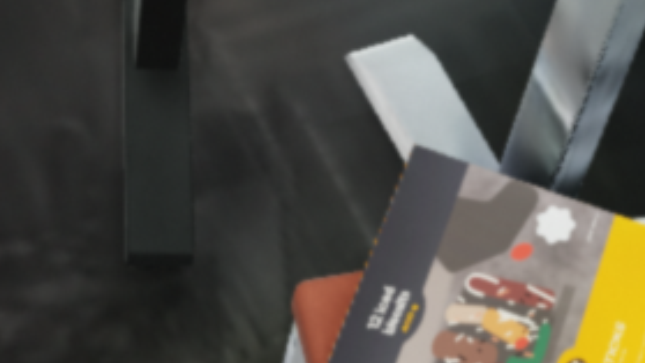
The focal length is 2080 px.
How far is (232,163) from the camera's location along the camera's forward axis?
7.721ft

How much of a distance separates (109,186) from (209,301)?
0.595ft

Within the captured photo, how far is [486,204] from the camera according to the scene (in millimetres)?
1636

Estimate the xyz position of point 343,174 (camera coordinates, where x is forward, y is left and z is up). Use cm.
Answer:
(236.3, -2.4, 0.8)

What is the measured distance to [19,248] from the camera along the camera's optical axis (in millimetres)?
2259

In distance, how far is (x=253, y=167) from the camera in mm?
2353

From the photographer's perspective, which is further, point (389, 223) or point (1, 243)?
point (1, 243)

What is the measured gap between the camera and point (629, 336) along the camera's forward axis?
1.58 meters

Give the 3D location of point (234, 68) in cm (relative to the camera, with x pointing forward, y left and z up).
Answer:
(242.7, 10.2, 13.2)

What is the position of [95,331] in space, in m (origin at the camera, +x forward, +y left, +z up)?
(2.214, 0.240, -0.159)

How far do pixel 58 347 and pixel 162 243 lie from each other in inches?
6.17

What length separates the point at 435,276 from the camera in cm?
159.5

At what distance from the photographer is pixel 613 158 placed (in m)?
2.42

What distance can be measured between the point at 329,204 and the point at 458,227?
0.72 m

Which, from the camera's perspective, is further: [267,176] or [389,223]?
[267,176]

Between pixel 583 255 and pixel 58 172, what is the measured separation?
2.822ft

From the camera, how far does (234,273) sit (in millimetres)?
2273

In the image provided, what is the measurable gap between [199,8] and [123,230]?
1.067 ft

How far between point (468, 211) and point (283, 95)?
0.81 metres

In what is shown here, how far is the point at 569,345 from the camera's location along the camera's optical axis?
5.165ft
